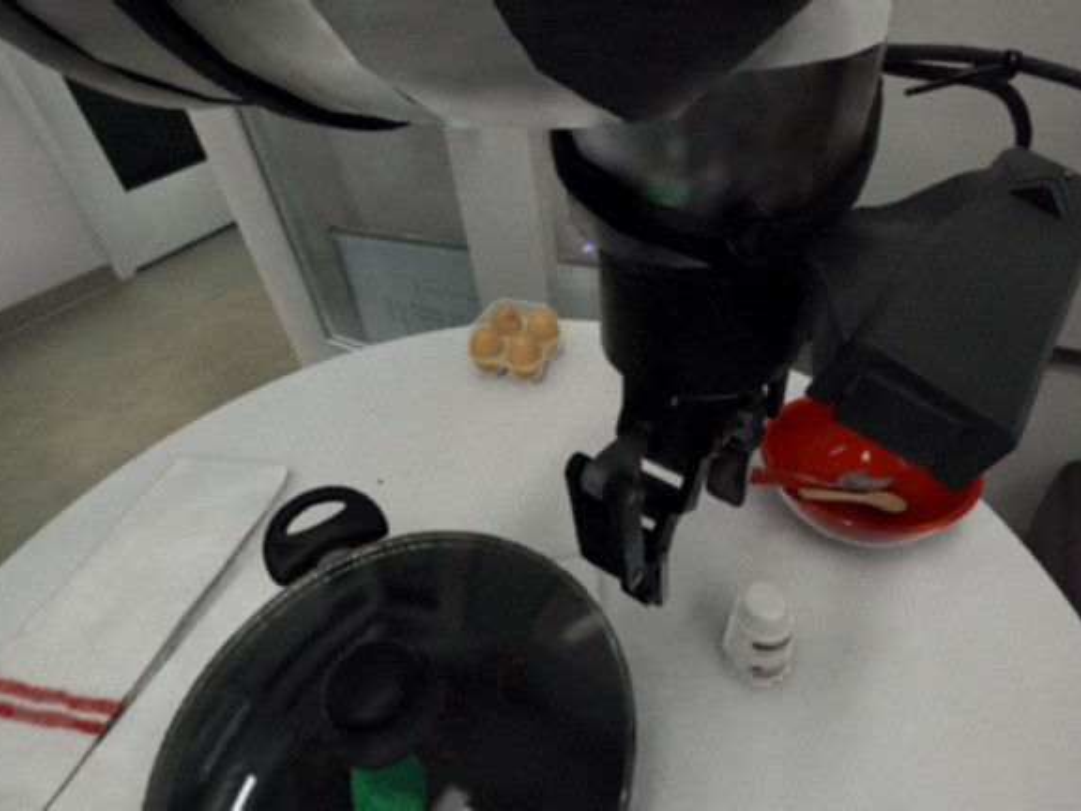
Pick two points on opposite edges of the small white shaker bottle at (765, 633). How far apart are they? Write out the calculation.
Real span ≈ 4.0 cm
Endpoints: (728, 630), (791, 636)
Apparent span = √((791 - 728)² + (636 - 630)²) = 63 px
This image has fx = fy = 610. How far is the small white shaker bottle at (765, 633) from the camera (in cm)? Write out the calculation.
Depth = focal length × real span / apparent span = 610 × 4.0 / 63 = 38.7 cm
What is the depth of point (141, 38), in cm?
10.4
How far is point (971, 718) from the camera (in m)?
0.387
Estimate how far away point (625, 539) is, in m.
0.213
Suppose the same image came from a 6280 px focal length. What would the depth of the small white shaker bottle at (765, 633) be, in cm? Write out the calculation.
Depth = focal length × real span / apparent span = 6280 × 4.0 / 63 = 398.7 cm
